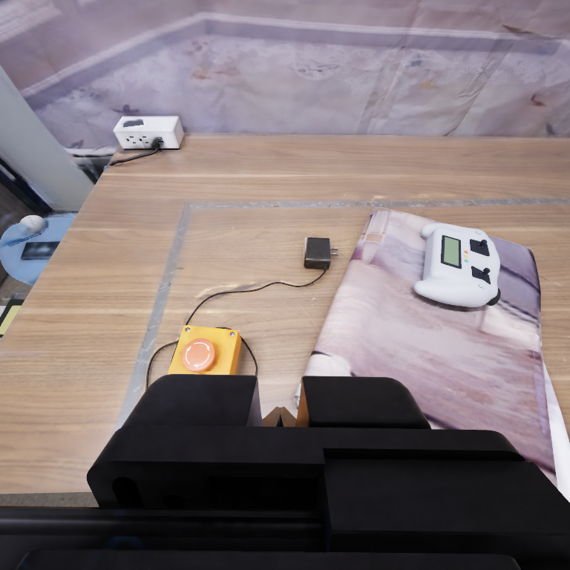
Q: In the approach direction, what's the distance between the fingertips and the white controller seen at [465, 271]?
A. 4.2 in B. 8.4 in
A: B
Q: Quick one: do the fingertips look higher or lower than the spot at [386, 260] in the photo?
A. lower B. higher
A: A
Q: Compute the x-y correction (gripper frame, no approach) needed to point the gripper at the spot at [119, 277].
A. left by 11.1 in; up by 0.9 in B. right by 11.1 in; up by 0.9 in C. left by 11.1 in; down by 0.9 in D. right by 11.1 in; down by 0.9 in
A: C
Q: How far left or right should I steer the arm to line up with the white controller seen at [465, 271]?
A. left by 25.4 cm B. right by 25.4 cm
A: B
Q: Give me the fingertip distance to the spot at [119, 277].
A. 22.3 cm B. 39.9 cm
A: B
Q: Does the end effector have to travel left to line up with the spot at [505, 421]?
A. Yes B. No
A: B
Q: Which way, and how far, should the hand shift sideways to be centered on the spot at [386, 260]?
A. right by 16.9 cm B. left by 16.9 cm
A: A
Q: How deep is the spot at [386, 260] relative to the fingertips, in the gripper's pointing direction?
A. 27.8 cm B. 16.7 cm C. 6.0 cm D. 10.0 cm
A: A
